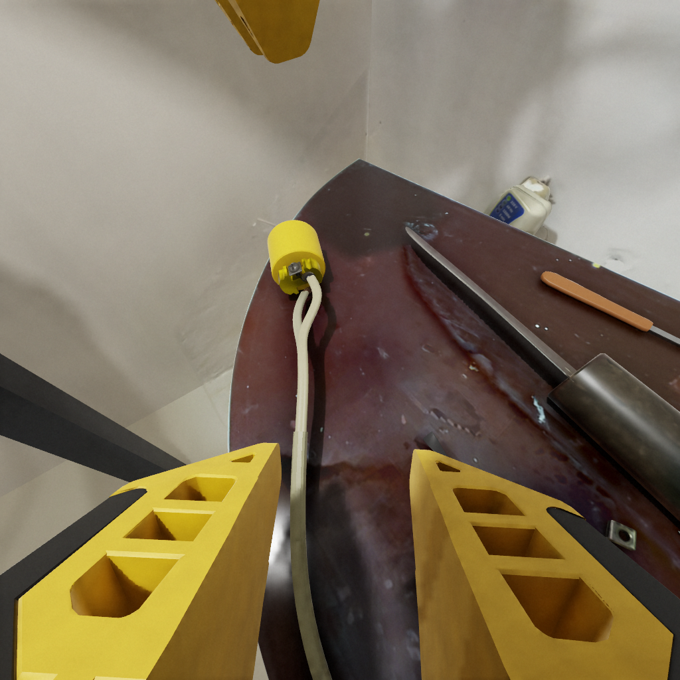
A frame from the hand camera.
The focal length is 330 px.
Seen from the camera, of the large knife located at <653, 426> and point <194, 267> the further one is point <194, 267>.
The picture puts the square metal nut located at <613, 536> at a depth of five inches.
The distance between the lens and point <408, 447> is six inches.
